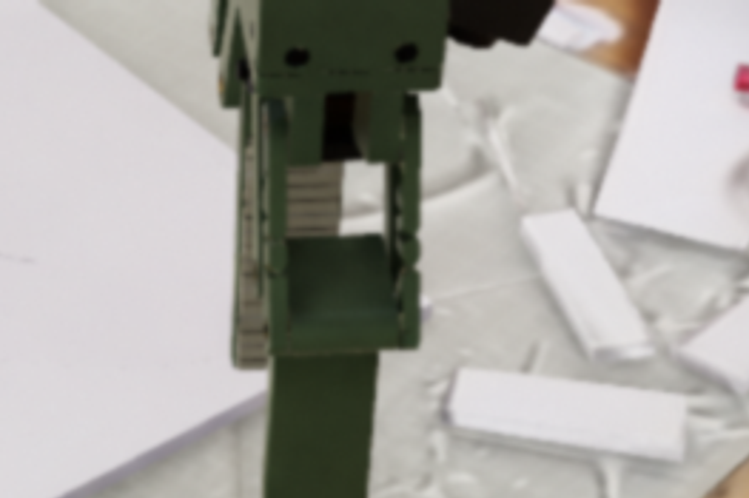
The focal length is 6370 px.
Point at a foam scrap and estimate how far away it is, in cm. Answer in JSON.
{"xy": [548, 405], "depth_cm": 155.5}
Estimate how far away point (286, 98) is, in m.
1.356
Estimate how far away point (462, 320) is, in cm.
158.9
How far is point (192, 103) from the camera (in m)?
1.653
